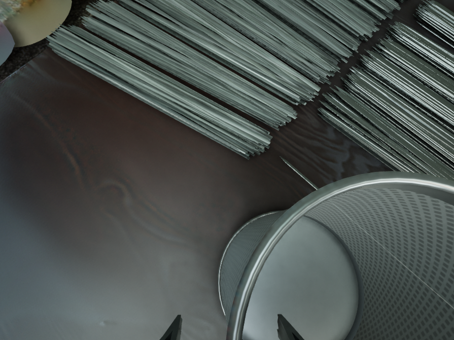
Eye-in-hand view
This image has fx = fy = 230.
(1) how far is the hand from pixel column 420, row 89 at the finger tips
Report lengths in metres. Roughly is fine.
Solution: 0.36 m.
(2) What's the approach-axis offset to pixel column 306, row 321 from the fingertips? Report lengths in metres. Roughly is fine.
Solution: 0.10 m.
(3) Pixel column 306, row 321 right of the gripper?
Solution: Yes.
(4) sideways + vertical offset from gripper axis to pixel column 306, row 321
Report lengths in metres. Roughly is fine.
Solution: 0.09 m right, 0.11 m down.
